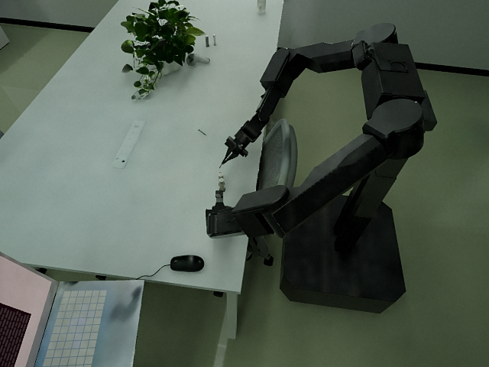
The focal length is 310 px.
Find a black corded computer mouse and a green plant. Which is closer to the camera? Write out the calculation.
Black corded computer mouse: pixel (189, 266), depth ~ 106.0 cm
Green plant: pixel (165, 48), depth ~ 152.3 cm
Depths: 106.0 < 152.3
Closer: black corded computer mouse
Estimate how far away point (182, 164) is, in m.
1.377
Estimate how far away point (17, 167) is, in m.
1.360
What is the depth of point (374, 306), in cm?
160.0
